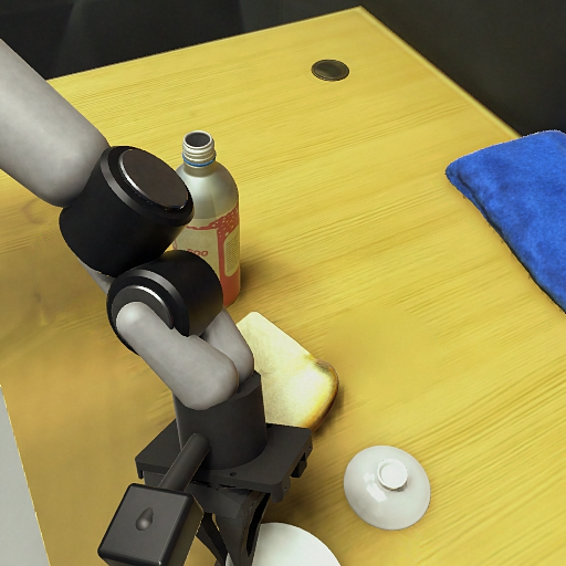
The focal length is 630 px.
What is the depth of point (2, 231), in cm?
71.9
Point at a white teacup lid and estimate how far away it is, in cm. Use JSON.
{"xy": [398, 481], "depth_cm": 52.0}
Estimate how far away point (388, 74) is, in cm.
96.0
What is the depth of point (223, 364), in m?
0.378
